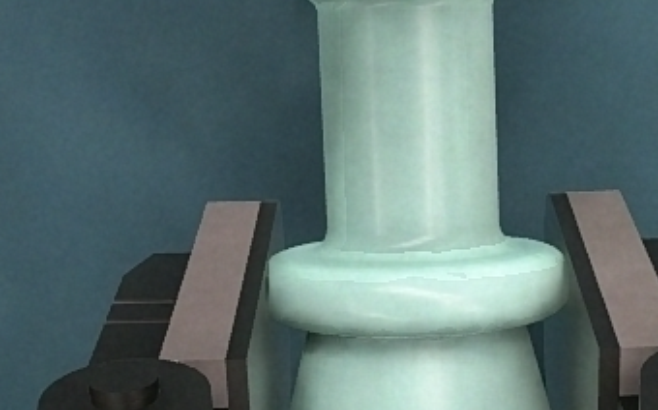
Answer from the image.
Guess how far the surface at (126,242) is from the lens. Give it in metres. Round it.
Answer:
About 0.19 metres
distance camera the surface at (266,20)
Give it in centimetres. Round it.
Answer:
About 19 centimetres
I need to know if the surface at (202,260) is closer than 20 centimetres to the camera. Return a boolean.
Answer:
True
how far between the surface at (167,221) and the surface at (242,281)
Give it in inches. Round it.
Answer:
About 2 inches
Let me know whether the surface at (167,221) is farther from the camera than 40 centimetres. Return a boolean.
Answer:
False
